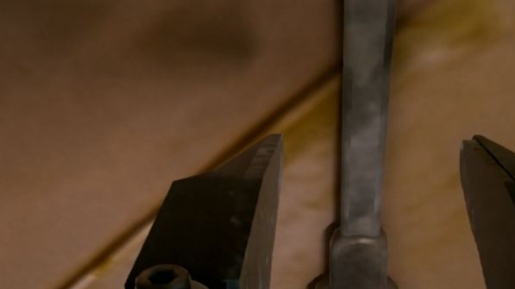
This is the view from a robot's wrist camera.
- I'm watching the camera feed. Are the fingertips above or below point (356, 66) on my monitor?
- below
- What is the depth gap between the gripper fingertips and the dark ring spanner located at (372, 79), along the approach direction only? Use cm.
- 2.8 centimeters
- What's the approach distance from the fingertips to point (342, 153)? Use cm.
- 3.7 centimeters
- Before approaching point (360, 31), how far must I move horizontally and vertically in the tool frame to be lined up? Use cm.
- left 0.2 centimeters, up 1.6 centimeters
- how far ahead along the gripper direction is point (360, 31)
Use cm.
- 2.4 centimeters
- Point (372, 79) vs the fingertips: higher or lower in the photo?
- higher
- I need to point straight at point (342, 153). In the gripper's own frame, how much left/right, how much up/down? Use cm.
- left 0.5 centimeters, down 1.6 centimeters
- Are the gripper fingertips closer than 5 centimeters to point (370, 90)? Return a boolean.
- true
